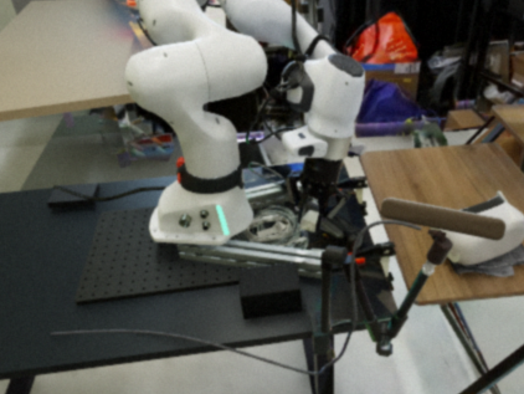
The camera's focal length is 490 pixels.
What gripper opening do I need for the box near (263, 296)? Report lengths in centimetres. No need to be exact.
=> 11 centimetres
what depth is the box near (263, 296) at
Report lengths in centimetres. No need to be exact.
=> 92 centimetres
